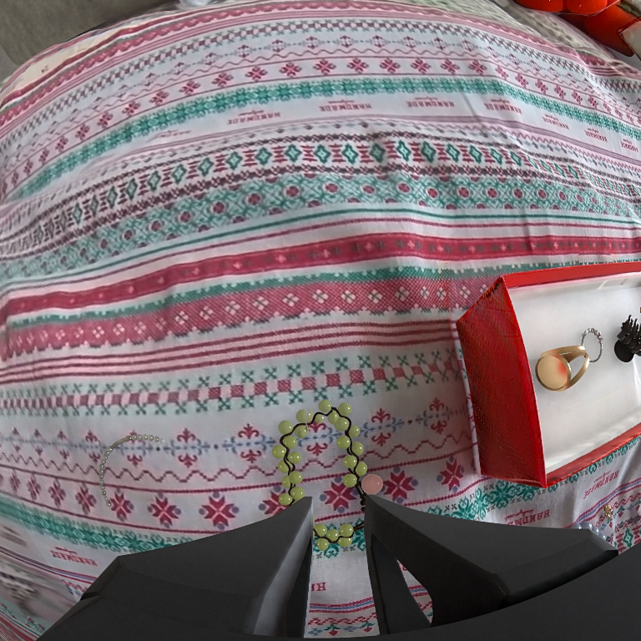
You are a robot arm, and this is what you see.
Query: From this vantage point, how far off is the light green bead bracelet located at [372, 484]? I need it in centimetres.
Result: Around 12.7 cm.
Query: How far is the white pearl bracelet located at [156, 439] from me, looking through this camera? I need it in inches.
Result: Somewhere near 5.2 in.
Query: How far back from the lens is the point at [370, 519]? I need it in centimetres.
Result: Estimated at 7.7 cm.
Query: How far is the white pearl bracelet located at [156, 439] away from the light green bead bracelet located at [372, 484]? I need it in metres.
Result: 0.104 m or so.
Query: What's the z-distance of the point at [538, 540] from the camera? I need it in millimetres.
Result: I'd estimate 28 mm.
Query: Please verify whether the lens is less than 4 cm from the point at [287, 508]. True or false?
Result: False.
